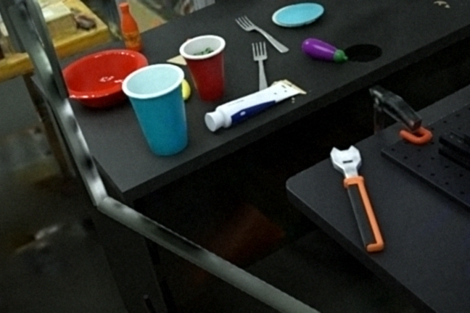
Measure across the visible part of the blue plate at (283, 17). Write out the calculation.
Actual size ≈ 10.1 cm
Edge pixels: (275, 19), (323, 7)
Size in the image = √((323 − 275)² + (19 − 7)²) = 49 px
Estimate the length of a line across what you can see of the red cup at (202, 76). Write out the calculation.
Actual size ≈ 11.3 cm
Edge pixels: (202, 36), (202, 99)
Size in the image = 99 − 36 = 63 px
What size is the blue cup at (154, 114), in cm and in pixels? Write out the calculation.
Actual size ≈ 14.2 cm
Edge pixels: (152, 66), (157, 154)
Size in the image = √((157 − 152)² + (154 − 66)²) = 88 px
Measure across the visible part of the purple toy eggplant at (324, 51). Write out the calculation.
Actual size ≈ 9.1 cm
Edge pixels: (302, 44), (348, 59)
Size in the image = √((348 − 302)² + (59 − 44)²) = 48 px
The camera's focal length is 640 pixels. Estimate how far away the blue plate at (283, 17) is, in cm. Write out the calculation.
Depth = focal length × actual size ÷ size in the image = 640 × 10.1 ÷ 49 = 131.9 cm
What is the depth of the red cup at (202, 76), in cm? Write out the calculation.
Depth = focal length × actual size ÷ size in the image = 640 × 11.3 ÷ 63 = 114.8 cm
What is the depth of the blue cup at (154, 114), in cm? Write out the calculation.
Depth = focal length × actual size ÷ size in the image = 640 × 14.2 ÷ 88 = 103.3 cm
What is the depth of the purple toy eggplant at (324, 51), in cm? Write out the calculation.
Depth = focal length × actual size ÷ size in the image = 640 × 9.1 ÷ 48 = 121.3 cm
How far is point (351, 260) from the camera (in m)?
1.771
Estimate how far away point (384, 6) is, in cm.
132.0
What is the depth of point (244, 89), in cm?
116.0
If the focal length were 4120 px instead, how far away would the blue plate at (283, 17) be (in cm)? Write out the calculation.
Depth = focal length × actual size ÷ size in the image = 4120 × 10.1 ÷ 49 = 849.2 cm
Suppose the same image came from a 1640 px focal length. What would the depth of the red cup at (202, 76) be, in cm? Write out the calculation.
Depth = focal length × actual size ÷ size in the image = 1640 × 11.3 ÷ 63 = 294.2 cm
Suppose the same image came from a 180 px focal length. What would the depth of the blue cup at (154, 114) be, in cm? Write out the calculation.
Depth = focal length × actual size ÷ size in the image = 180 × 14.2 ÷ 88 = 29.0 cm
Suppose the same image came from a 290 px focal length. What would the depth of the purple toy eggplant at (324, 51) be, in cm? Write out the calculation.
Depth = focal length × actual size ÷ size in the image = 290 × 9.1 ÷ 48 = 55.0 cm
